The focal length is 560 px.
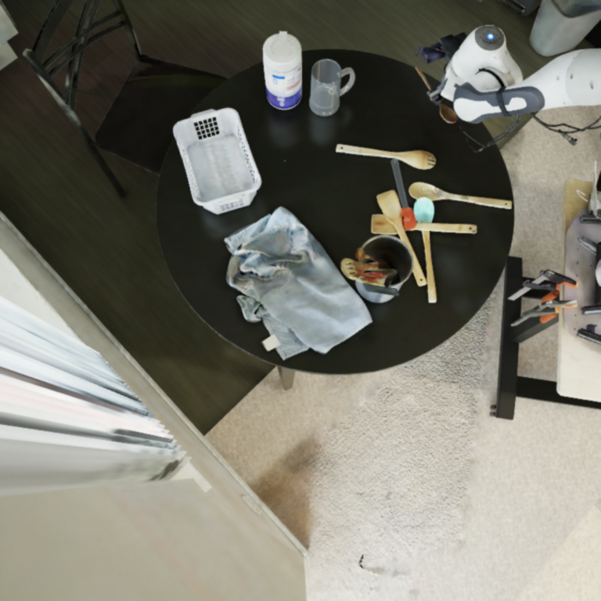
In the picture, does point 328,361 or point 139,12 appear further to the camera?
point 139,12

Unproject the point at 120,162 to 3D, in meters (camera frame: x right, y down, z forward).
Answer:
(-0.815, -0.624, 2.551)

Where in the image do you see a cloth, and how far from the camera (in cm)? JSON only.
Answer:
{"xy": [275, 251], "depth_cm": 161.6}

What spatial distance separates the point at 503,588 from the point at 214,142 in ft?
6.086

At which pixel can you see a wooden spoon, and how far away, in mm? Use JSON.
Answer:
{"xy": [422, 192], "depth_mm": 1669}

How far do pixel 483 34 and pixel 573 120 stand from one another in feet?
5.080

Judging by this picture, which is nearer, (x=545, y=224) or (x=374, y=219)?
(x=374, y=219)

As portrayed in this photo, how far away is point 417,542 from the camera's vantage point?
2091mm

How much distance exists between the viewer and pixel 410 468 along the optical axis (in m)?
2.167

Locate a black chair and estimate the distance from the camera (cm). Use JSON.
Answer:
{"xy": [153, 117], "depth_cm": 211.9}

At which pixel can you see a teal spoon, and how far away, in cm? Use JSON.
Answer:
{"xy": [431, 296], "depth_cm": 157.3}

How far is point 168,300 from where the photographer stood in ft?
7.764

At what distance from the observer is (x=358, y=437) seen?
2199 mm

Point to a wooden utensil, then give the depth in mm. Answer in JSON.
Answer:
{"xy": [435, 227], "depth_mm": 1616}

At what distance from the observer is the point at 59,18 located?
5.753ft

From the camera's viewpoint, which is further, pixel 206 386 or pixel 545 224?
pixel 545 224

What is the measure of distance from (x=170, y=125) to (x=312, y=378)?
43.87 inches

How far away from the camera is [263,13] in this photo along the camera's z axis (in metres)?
2.790

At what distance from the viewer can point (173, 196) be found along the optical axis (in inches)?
65.71

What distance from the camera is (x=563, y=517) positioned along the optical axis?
2118 mm

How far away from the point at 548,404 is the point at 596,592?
0.682 meters

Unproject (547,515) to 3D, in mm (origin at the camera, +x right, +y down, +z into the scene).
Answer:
(927, 807, 2120)

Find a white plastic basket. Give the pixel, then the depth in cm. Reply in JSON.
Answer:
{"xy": [208, 160], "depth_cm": 169.9}
